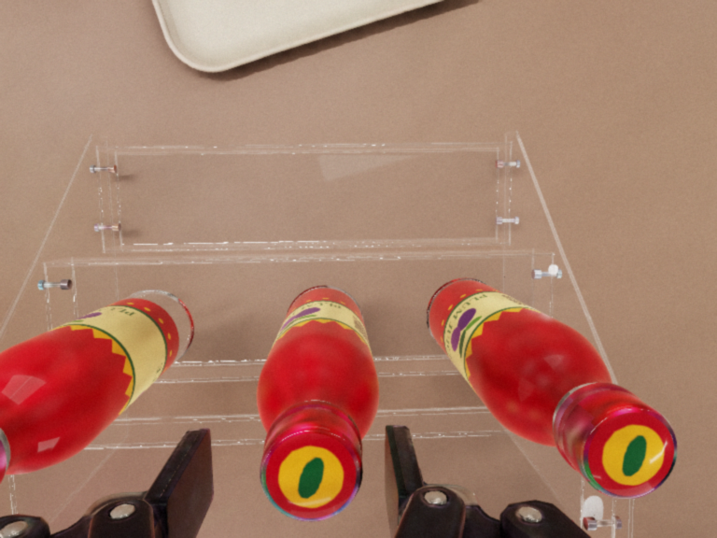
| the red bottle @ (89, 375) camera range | 7.5 inches. |
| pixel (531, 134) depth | 15.5 inches. |
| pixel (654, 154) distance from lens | 15.7 inches. |
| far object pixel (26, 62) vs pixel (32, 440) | Pixel (26, 62). |
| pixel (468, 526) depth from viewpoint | 4.3 inches. |
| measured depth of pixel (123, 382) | 8.4 inches. |
